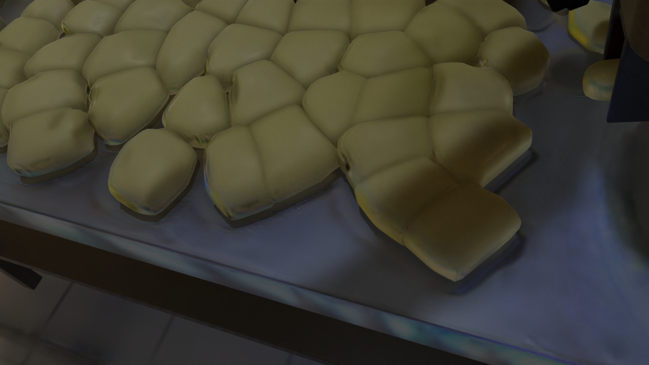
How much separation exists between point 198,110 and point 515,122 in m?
0.209

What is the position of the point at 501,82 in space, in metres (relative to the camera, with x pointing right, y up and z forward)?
(0.114, 0.064, 0.338)

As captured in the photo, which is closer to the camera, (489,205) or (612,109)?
(489,205)

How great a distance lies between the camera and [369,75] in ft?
1.187

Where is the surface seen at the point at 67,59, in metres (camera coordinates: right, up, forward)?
(-0.205, 0.098, 0.418)

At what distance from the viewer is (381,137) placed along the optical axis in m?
0.322

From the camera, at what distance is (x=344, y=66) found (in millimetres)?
372

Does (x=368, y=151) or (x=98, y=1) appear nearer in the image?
(x=368, y=151)

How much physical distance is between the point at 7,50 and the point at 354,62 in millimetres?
296

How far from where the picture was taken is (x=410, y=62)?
1.184 feet

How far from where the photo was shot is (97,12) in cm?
44.7

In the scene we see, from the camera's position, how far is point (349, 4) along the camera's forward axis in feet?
1.335

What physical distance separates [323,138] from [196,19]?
0.556 feet

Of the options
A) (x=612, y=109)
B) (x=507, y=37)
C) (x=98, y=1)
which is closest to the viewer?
(x=612, y=109)

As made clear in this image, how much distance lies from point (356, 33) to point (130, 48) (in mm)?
178

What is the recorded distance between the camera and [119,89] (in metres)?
0.391

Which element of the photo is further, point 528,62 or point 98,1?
point 98,1

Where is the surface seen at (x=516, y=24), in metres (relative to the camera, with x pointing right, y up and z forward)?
(0.136, 0.112, 0.374)

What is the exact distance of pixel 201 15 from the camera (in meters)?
0.427

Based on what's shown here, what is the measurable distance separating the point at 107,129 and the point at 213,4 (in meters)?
0.137

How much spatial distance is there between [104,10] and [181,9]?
69mm

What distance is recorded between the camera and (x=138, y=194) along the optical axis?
1.104 feet

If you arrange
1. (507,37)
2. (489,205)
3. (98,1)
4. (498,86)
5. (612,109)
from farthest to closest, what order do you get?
(98,1), (507,37), (498,86), (612,109), (489,205)
